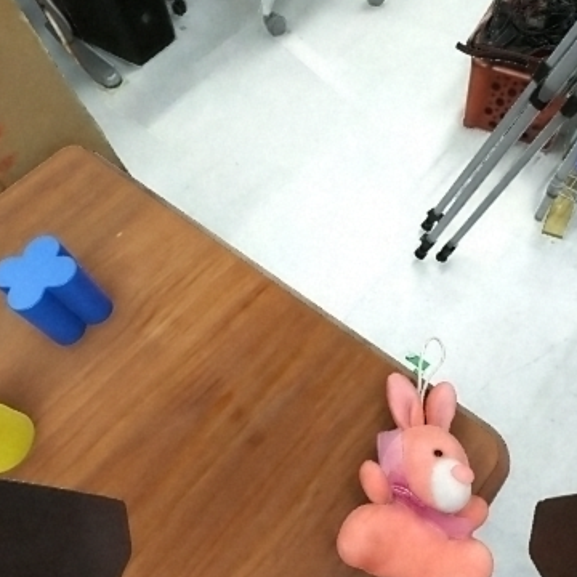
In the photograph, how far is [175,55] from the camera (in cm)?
170.7

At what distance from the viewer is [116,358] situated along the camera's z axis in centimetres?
25.0

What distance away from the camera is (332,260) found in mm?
1172

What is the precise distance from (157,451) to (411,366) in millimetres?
853

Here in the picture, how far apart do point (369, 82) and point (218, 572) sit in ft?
5.08

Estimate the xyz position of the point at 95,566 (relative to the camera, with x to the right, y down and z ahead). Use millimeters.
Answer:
(-29, 42, 70)

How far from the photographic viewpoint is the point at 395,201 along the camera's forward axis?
124.4 centimetres

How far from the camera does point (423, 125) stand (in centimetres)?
137.5

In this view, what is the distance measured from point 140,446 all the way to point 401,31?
1745 mm

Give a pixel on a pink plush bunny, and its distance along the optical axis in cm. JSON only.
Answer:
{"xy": [409, 547], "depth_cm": 16.0}

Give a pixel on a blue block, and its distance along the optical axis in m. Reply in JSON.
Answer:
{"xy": [74, 305], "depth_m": 0.244}

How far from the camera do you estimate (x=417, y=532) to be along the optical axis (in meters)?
0.16

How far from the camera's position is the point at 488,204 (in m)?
0.96

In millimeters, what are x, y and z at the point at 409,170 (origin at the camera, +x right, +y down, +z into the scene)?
(343, -317, 1293)

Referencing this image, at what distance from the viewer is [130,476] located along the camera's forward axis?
0.709ft

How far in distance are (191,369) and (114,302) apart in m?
0.07
